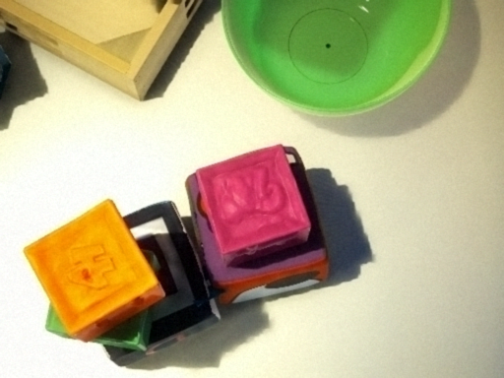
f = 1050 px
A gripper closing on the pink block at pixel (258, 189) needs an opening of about 2in.
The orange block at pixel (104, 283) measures 2in across.
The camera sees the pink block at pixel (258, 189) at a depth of 24in.
